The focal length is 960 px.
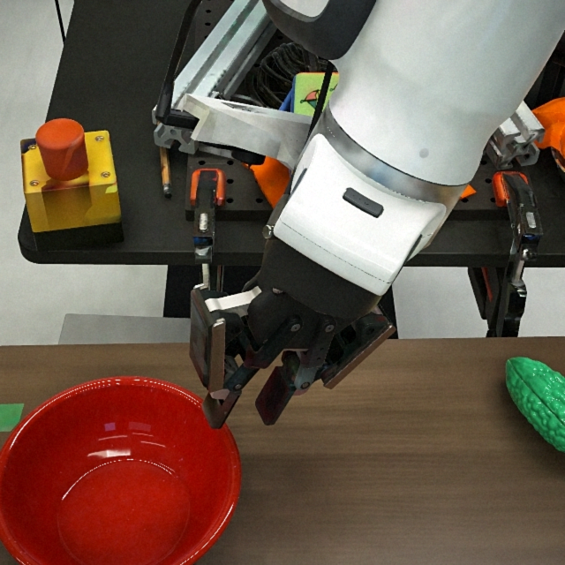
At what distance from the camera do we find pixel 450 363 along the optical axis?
2.467ft

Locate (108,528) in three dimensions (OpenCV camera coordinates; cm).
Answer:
(-11.7, 16.5, 64.0)

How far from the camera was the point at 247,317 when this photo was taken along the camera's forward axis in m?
0.58

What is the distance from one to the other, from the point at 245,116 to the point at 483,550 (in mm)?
330

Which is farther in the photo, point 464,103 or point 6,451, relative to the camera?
point 6,451

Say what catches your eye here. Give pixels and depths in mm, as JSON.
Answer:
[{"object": "yellow emergency stop box", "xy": [72, 193], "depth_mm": 752}, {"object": "pencil", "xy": [165, 157], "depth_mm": 868}]

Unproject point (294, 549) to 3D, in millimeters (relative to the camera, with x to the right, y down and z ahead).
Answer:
(8, 178, 640)

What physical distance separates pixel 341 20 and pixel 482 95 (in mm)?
81

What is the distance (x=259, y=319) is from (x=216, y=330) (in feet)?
0.10

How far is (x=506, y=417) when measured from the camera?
2.355 feet

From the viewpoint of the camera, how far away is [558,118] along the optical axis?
2.899 feet

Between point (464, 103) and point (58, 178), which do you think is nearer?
point (464, 103)

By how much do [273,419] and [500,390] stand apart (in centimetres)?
19.9

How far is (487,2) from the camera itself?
16.92 inches

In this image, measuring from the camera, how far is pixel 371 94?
475mm

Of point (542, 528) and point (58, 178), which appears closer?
point (542, 528)

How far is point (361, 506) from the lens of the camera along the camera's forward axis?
66.3 cm

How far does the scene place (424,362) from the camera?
2.467 feet
